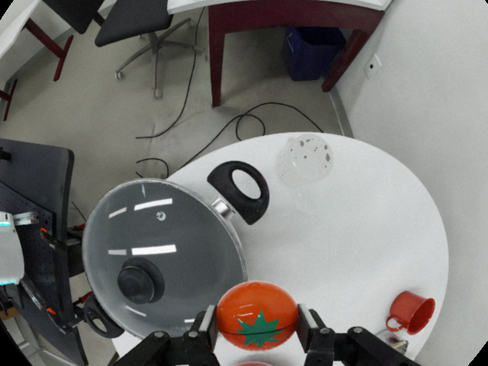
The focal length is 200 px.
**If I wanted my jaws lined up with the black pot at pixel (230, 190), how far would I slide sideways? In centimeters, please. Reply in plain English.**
For the fingers to line up with the black pot at pixel (230, 190), the hand should shift 2.8 centimeters left.

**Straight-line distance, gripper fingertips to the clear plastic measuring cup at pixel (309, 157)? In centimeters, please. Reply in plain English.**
The clear plastic measuring cup at pixel (309, 157) is located 20.1 centimeters from the end effector's fingertips.

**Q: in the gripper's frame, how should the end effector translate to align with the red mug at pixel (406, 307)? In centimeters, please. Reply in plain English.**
The lateral and vertical move bringing the gripper in line with the red mug at pixel (406, 307) is 32.5 centimeters right and 15.7 centimeters down.

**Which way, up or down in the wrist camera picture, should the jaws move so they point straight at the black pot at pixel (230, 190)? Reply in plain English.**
To line up on the black pot at pixel (230, 190), the camera view shows the gripper should go up.

